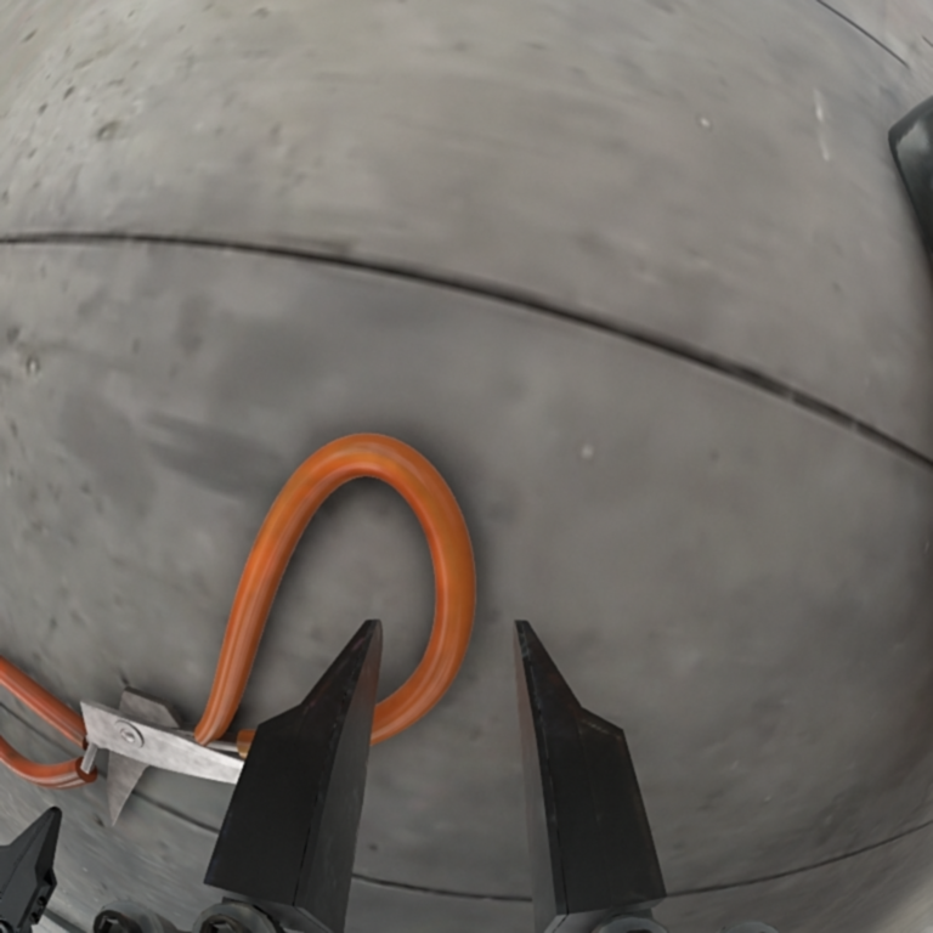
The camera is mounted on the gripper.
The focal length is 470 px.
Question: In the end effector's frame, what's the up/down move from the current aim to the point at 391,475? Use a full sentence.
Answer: In the gripper frame, the vertical correction needed to align with the point at 391,475 is 2.8 cm up.

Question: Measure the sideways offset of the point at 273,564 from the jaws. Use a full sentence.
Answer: The TCP must translate sideways to align with the point at 273,564, by 3.8 cm to the left.

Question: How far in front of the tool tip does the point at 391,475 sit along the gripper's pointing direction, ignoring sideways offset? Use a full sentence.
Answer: For the fingertips to be even with the point at 391,475, the arm must advance 1.2 cm.

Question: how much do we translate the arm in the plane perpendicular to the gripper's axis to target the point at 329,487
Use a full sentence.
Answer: To center the point at 329,487 on the tool axis, the gripper moves 2.4 cm to the left and 2.5 cm up.

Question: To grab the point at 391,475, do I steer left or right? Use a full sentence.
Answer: From the hand's current position, the point at 391,475 is to the left.

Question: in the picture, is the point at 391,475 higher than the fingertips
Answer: Yes.

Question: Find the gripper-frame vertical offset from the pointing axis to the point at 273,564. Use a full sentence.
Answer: Looking through the wrist camera, the vertical separation between the gripper's forward line and the point at 273,564 is 0.9 cm up.

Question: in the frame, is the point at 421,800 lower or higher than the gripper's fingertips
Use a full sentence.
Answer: The point at 421,800 is lower in the frame.

